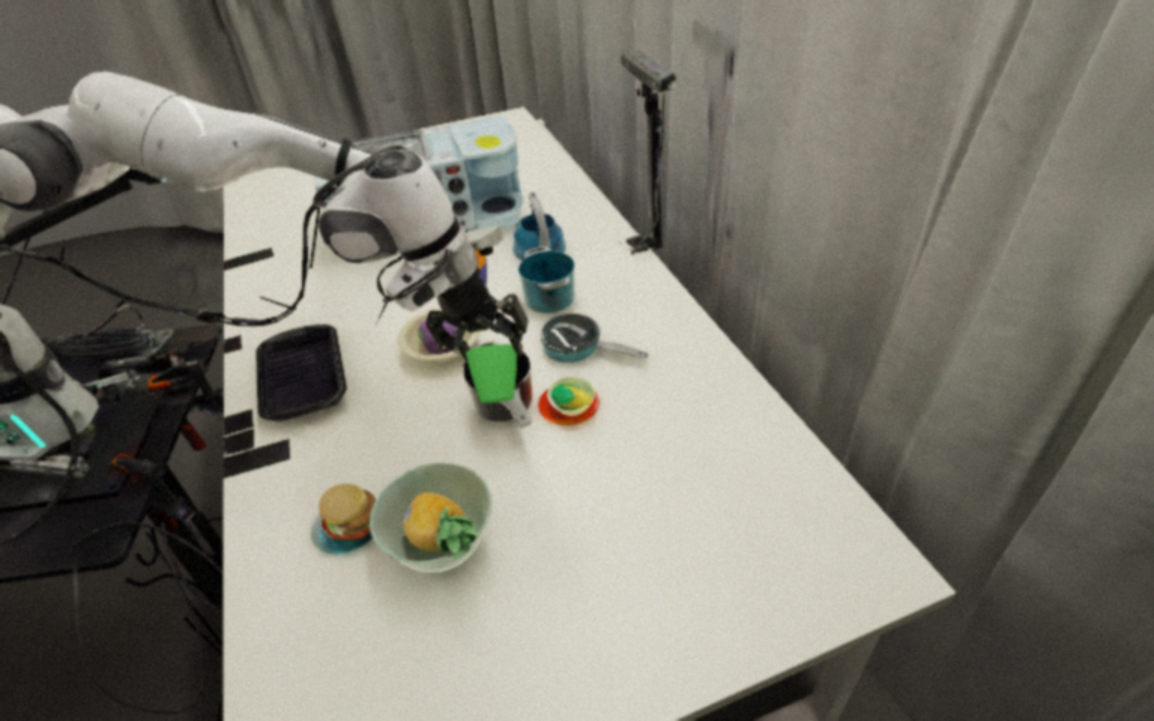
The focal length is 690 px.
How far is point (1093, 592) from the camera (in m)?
1.01
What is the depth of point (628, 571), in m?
0.96
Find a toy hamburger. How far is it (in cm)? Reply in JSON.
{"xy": [350, 499], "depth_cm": 99.6}
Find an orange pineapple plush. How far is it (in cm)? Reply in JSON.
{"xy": [444, 532], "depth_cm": 89.5}
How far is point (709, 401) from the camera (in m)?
1.19
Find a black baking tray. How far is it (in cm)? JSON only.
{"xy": [290, 388], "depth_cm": 128.1}
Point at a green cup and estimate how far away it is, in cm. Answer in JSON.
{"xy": [502, 370], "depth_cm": 102.9}
